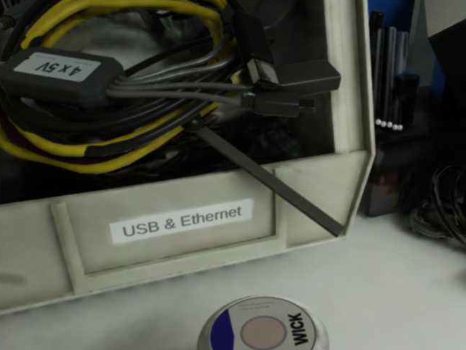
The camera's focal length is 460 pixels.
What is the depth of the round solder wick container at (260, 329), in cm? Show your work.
Actual span ≈ 4.3 cm
Edge pixels: (196, 349), (329, 349)
Apparent span = 329 − 196 = 133 px
Depth = focal length × actual span / apparent span = 460 × 4.3 / 133 = 14.9 cm
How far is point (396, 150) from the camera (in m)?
0.321
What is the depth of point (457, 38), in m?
0.304
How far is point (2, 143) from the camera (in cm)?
21.2
